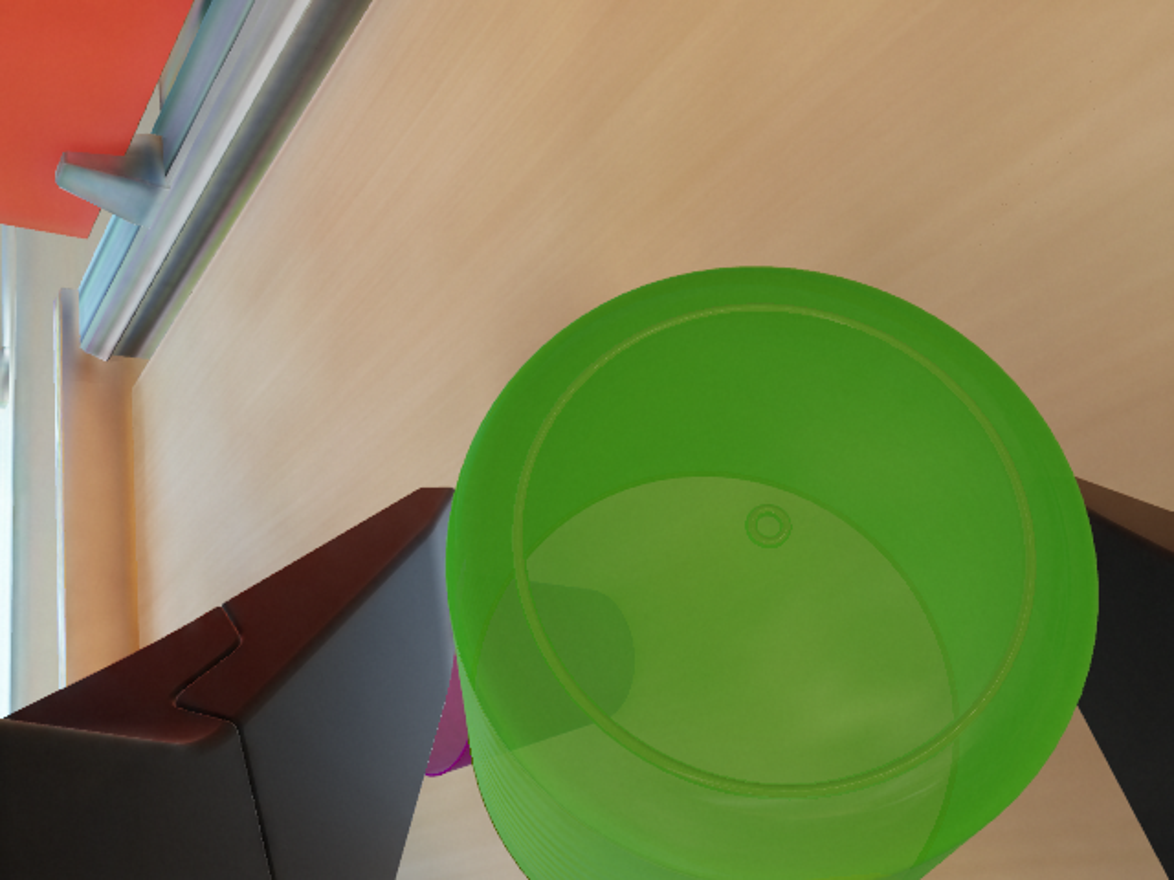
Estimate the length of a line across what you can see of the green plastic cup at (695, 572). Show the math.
Real span: about 5.2 cm
Edge pixels: (446, 572), (1096, 572)
Apparent span = 1096 - 446 = 650 px
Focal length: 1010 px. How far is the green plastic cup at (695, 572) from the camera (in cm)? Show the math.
Distance = focal length * real span / apparent span = 1010 * 5.2 / 650 = 8.1 cm
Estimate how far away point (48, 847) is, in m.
0.044
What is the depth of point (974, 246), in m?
0.299
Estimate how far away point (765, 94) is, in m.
0.369
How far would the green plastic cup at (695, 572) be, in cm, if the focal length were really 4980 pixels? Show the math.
Distance = focal length * real span / apparent span = 4980 * 5.2 / 650 = 39.8 cm
